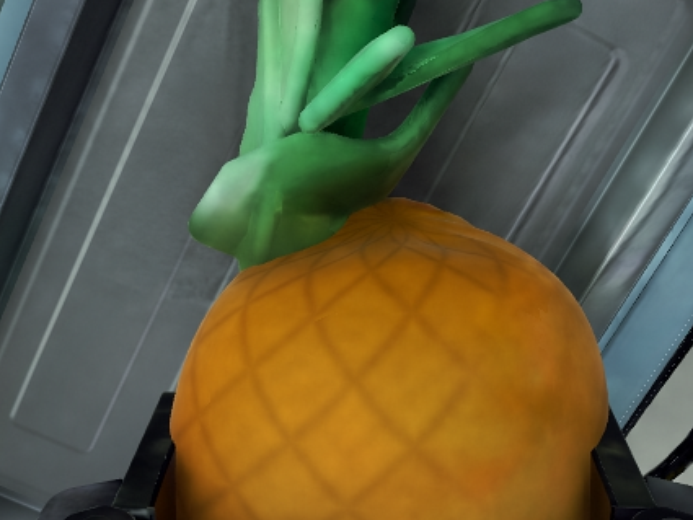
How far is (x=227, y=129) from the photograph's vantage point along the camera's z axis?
22.4 cm

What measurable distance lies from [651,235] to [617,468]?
81mm

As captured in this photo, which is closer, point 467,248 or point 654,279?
point 467,248

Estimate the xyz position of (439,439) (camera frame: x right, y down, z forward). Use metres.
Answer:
(0.014, 0.027, 0.142)

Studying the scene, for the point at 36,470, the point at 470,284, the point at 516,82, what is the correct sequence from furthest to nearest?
the point at 36,470, the point at 516,82, the point at 470,284

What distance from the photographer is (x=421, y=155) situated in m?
0.225

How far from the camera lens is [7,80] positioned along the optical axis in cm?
21.1

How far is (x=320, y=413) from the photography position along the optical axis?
0.471ft

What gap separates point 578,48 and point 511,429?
0.106m

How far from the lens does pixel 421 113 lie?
165 millimetres

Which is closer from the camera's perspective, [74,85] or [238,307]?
[238,307]

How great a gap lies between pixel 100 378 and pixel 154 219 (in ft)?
0.154

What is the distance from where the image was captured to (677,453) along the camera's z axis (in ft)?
0.844

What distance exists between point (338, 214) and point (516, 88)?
0.224ft

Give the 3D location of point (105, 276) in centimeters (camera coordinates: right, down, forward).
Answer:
(-6.0, 0.4, 23.9)

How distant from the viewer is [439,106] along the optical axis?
0.169 m

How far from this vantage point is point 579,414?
0.508ft
